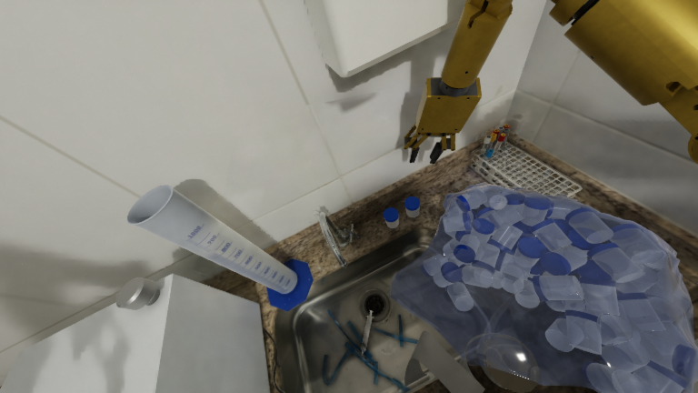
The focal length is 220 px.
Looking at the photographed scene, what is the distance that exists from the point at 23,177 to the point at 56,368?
0.316 metres

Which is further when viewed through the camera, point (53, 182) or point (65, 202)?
point (65, 202)

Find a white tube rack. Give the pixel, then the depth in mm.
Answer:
(546,173), 586 mm

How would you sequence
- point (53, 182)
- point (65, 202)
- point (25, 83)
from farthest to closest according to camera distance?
point (65, 202), point (53, 182), point (25, 83)

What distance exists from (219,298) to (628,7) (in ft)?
2.382

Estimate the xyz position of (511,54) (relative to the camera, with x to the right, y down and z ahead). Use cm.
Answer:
(39.1, -34.3, 52.0)

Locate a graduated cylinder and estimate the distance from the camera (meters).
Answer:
(212, 242), 0.378 meters

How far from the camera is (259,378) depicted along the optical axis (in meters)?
0.489

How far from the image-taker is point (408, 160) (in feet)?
2.114

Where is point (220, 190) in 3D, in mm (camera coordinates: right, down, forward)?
(-282, -13, 472)

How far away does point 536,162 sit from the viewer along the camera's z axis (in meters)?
0.613

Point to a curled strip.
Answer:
(448,373)

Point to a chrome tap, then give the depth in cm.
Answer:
(340, 260), 47.4 cm

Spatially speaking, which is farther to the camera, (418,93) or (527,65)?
(527,65)

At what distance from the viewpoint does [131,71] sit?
295 millimetres

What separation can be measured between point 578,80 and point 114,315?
1.041m

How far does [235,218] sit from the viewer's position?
1.784 ft

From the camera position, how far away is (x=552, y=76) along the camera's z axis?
1.691 feet

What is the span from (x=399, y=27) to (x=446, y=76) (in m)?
0.095

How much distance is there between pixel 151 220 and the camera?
0.299m

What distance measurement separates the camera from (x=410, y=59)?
434mm
